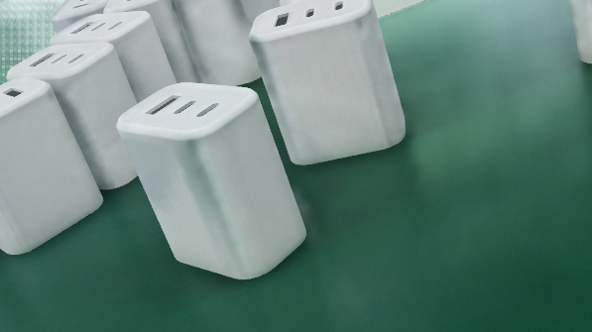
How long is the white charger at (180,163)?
66 mm

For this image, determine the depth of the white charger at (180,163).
251 mm

